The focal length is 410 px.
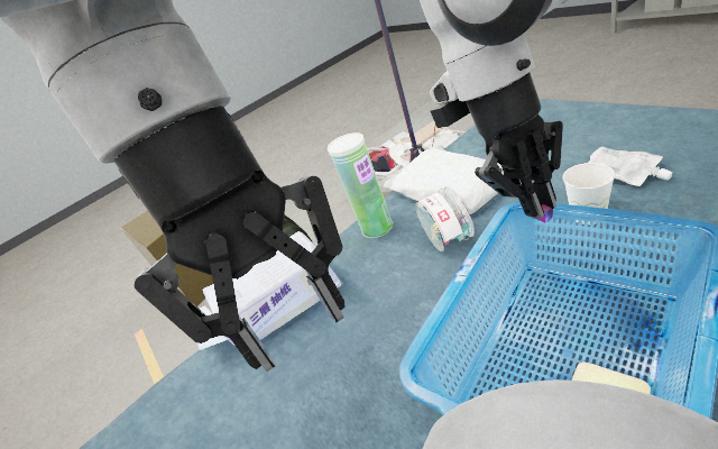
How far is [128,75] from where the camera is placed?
21.3cm

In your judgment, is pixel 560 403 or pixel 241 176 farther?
pixel 241 176

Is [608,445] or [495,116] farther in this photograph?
[495,116]

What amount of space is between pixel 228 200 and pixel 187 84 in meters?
0.074

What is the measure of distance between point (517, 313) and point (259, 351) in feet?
1.366

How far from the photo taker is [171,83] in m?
0.222

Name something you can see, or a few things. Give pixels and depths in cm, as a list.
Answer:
- green can (378, 219): 80.4 cm
- blue plastic basket (693, 331): 39.9 cm
- white pouch (622, 161): 73.2 cm
- clear plastic jar (457, 226): 67.6 cm

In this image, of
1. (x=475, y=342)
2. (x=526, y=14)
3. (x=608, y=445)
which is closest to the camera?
(x=608, y=445)

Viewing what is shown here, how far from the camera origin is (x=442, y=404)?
0.410 metres

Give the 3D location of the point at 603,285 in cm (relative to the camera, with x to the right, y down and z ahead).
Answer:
(33.7, 8.5, 56.9)

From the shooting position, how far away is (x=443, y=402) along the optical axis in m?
0.411

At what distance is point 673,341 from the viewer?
0.468 metres

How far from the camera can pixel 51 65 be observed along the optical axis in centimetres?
21.3

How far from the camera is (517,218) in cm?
61.1

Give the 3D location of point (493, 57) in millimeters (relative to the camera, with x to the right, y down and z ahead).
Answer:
(140, -173, 428)

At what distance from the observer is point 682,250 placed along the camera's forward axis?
1.634 ft

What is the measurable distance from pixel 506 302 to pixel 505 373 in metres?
0.111

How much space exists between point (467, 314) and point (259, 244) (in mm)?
341
